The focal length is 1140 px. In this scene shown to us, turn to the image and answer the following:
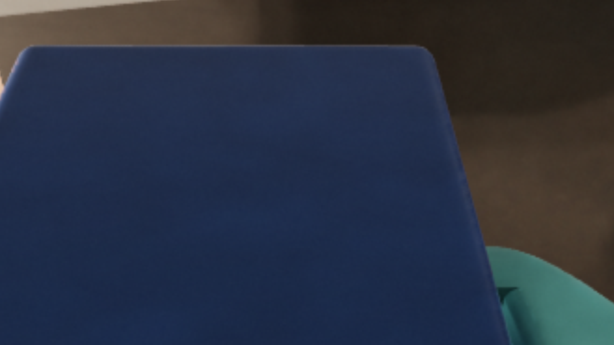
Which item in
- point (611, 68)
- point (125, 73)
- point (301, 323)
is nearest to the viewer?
point (301, 323)

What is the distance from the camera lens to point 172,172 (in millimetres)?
62

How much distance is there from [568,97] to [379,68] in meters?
0.05

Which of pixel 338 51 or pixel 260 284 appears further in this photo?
pixel 338 51

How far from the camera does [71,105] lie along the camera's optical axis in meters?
0.07

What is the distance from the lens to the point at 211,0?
0.11 metres

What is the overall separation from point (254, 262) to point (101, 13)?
0.06 metres

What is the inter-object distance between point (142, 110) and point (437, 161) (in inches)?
0.71

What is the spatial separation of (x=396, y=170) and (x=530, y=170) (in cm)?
6.0

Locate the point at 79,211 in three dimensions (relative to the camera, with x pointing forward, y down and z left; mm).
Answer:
(59, 2, 12)

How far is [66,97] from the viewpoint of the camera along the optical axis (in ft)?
0.23

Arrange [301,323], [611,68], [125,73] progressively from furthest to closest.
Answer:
[611,68] → [125,73] → [301,323]

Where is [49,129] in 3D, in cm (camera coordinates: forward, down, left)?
(6.6, -0.3, 1.5)

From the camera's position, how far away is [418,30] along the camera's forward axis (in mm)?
111

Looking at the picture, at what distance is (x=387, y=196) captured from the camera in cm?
6.0

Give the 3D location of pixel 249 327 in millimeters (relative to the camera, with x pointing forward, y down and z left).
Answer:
(51, 7, 3)

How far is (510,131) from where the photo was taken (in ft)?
0.39

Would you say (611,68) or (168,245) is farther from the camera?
(611,68)

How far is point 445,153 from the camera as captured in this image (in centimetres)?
6.4

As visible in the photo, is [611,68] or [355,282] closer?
[355,282]

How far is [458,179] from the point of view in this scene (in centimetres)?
6.2

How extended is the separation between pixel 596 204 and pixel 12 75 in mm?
71
